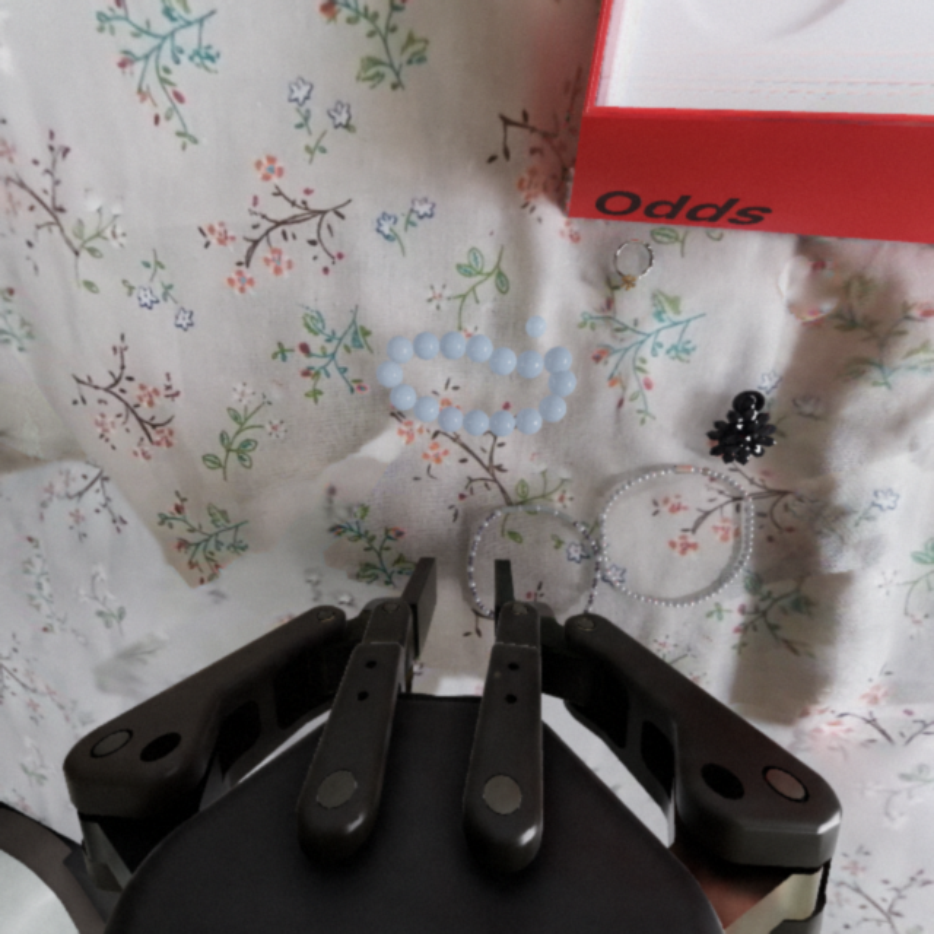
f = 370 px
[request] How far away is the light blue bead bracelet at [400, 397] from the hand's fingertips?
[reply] 82 mm
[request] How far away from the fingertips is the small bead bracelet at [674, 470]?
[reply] 98 mm
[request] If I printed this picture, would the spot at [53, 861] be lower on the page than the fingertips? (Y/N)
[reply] Y
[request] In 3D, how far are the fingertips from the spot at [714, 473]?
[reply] 112 mm
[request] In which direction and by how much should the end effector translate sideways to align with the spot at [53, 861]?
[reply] left: 270 mm
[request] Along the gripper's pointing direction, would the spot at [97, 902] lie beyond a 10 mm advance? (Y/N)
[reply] Y
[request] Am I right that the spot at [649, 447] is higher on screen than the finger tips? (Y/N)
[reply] Y
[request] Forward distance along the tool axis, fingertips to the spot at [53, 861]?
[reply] 24 mm
